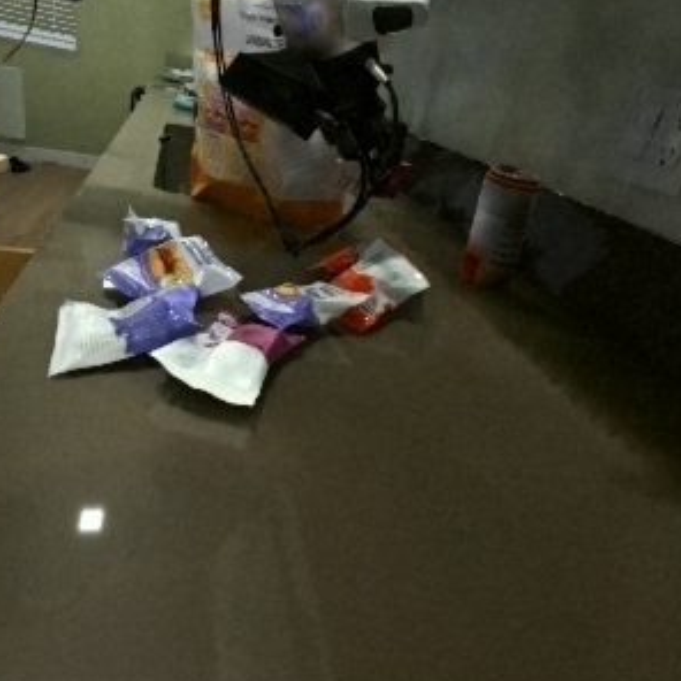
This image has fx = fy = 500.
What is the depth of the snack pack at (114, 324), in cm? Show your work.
True span ≈ 9.5 cm
Edges: (55, 338), (193, 307)
Span in the image = √((193 - 55)² + (338 - 307)²) = 141 px
Depth = focal length · true span / span in the image = 500 · 9.5 / 141 = 33.7 cm
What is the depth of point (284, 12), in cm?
41.5
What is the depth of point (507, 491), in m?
0.30
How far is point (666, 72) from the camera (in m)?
0.55
